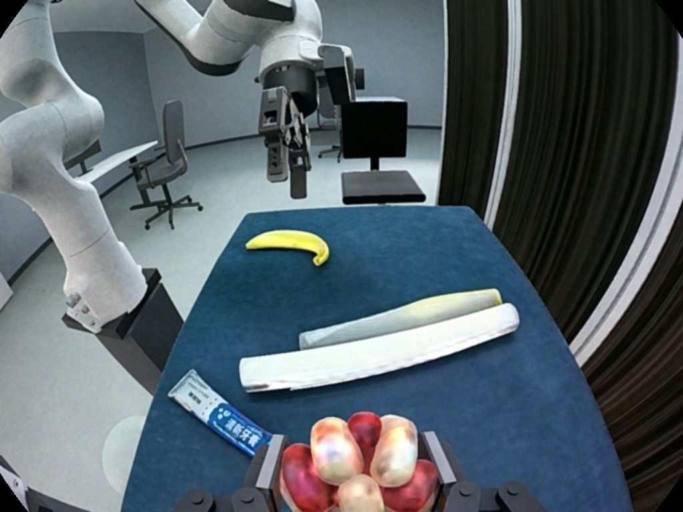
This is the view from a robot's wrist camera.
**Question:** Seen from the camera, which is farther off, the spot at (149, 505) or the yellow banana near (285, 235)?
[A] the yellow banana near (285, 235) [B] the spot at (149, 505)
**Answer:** [A] the yellow banana near (285, 235)

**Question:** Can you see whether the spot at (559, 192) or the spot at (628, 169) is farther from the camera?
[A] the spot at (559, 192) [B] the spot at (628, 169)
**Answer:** [A] the spot at (559, 192)

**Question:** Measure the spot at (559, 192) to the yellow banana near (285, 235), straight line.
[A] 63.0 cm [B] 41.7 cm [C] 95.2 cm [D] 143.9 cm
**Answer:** [A] 63.0 cm

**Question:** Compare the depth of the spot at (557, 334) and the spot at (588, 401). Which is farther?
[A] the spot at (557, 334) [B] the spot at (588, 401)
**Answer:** [A] the spot at (557, 334)

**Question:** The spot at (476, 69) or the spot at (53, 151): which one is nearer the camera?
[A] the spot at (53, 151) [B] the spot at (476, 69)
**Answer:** [A] the spot at (53, 151)

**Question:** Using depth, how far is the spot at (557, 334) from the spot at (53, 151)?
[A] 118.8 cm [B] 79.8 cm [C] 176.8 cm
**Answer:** [B] 79.8 cm

